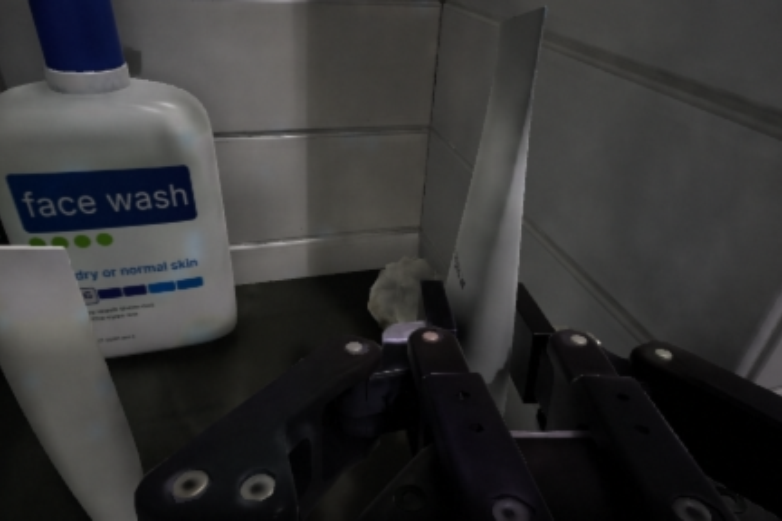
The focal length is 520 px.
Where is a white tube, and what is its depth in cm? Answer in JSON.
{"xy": [4, 279], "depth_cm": 13.6}
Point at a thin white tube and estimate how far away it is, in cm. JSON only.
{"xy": [484, 293], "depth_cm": 12.9}
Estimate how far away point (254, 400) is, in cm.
9.6
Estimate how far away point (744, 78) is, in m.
0.126
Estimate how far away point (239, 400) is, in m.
0.271
